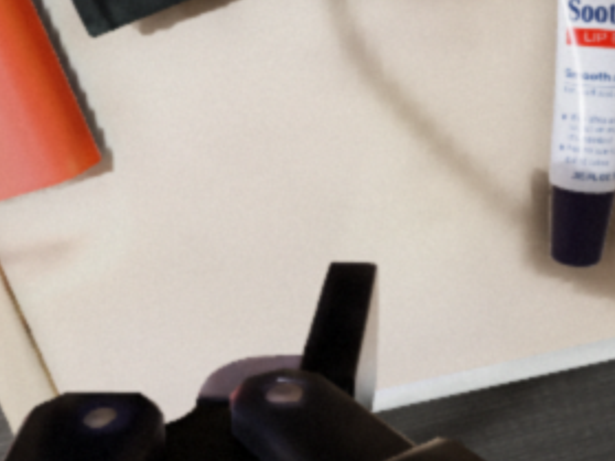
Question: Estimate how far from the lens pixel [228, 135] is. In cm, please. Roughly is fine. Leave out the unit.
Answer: 29

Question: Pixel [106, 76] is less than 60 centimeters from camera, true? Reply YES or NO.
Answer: YES

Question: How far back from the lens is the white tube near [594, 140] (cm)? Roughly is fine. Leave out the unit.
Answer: 26

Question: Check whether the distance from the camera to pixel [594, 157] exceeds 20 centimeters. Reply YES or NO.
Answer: YES

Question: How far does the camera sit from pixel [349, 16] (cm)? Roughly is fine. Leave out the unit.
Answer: 27

